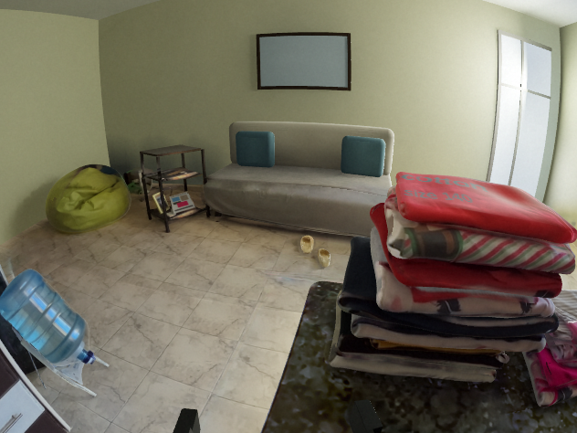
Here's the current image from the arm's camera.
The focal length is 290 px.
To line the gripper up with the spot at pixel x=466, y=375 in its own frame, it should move 26 centimeters right and 13 centimeters down.
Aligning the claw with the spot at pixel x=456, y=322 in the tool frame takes 19 centimeters right and 3 centimeters down.
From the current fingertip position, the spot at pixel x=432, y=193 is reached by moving 17 centimeters right, 9 centimeters up and 18 centimeters forward.
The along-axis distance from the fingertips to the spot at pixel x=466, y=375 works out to 14 centimeters.
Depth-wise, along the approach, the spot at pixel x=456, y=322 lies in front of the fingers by 12 centimeters.
